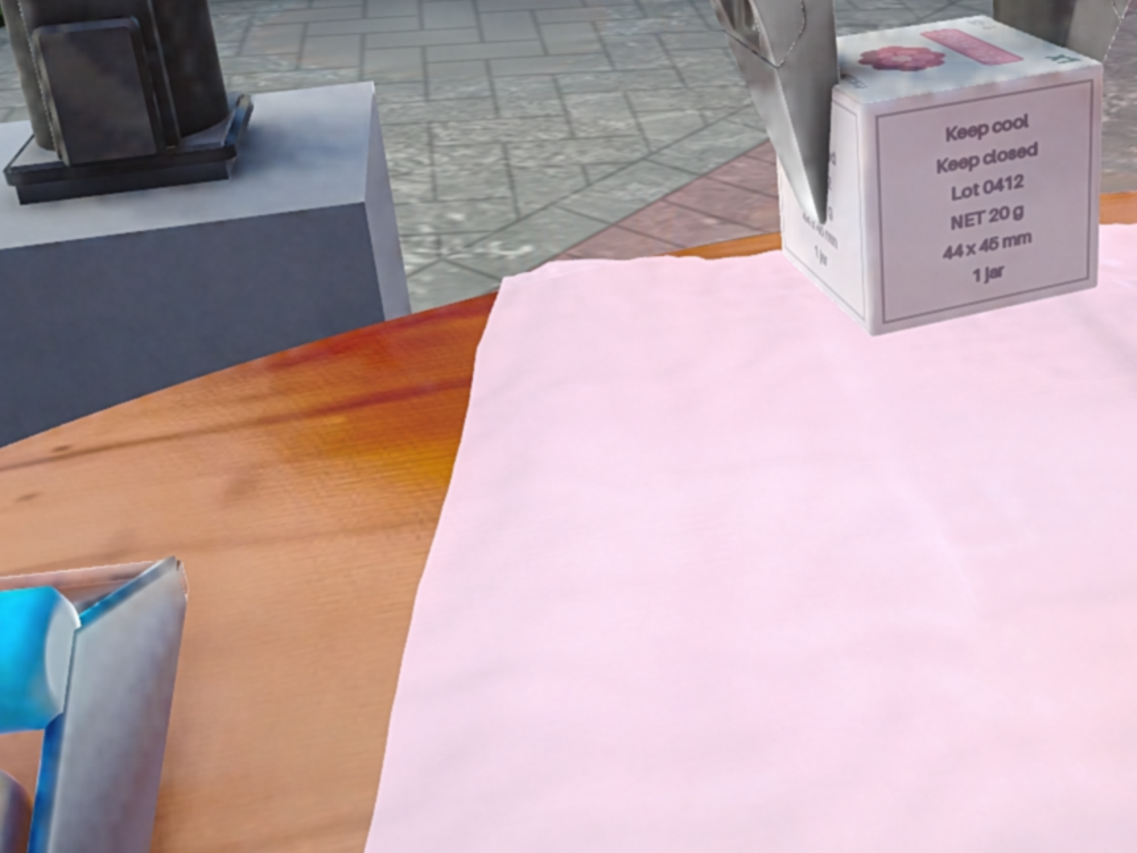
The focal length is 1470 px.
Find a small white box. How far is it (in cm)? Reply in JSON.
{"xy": [926, 155], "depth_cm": 24.3}
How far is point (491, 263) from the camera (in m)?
1.746
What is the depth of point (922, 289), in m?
0.251
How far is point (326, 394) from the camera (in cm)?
30.2
